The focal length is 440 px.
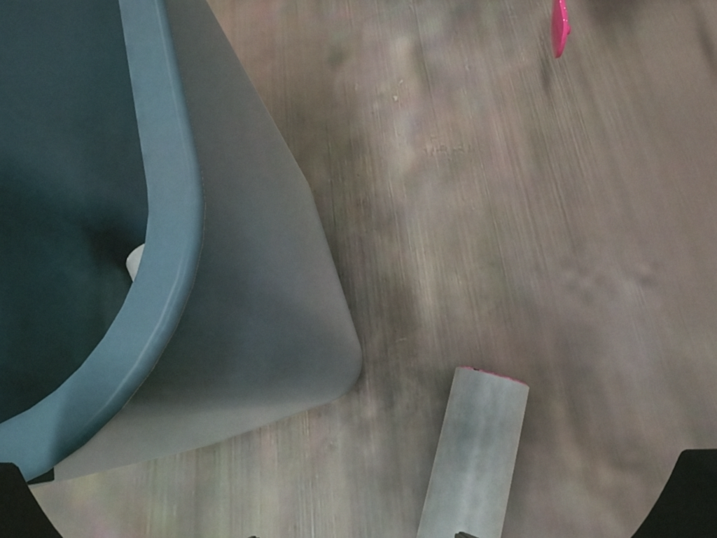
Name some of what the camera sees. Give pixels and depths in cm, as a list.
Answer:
- white lint roller refill [460,474]: 23.5 cm
- pink lint roller handle [559,33]: 24.7 cm

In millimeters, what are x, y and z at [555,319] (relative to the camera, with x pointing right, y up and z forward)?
(128, -33, 287)

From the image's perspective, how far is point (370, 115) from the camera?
370 millimetres

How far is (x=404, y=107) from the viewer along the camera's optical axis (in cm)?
36.4

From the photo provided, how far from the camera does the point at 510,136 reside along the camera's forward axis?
0.334 metres

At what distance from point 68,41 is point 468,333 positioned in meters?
0.288

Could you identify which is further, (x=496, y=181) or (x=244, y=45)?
(x=244, y=45)

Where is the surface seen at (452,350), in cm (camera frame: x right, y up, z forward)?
(6.3, -5.5, 29.6)

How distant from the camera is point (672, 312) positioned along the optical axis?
27.2 centimetres

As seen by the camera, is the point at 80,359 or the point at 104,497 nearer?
the point at 80,359

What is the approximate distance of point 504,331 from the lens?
0.958 ft

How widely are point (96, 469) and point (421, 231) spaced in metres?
0.241

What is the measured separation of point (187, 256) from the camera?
7.7cm

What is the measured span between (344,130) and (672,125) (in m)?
0.240

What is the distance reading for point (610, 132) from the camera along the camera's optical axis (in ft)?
1.037

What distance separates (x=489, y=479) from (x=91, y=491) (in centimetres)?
28.8

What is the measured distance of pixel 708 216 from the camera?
28.4 cm

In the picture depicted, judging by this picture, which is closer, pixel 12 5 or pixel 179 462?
pixel 12 5
